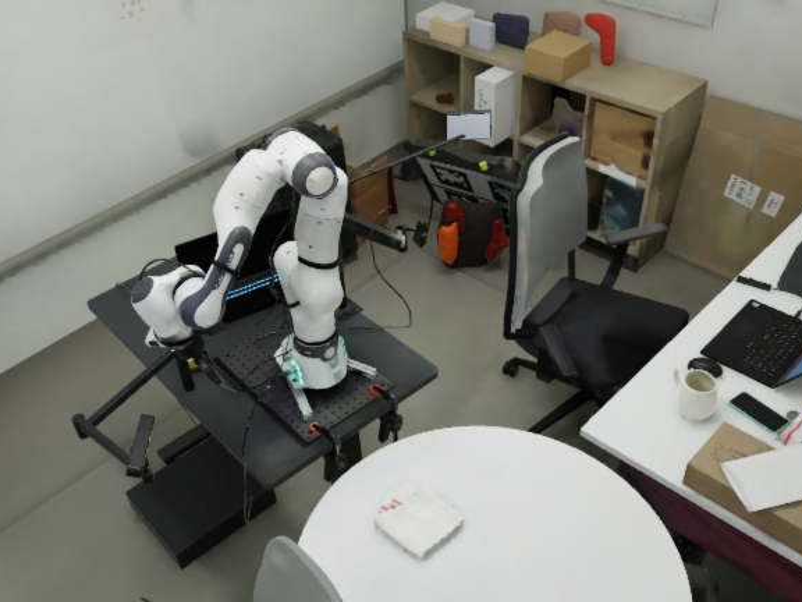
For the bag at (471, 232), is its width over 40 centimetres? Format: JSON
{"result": false}
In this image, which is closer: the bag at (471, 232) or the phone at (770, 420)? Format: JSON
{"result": "phone"}
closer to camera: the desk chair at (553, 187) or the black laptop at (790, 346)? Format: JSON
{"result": "black laptop"}
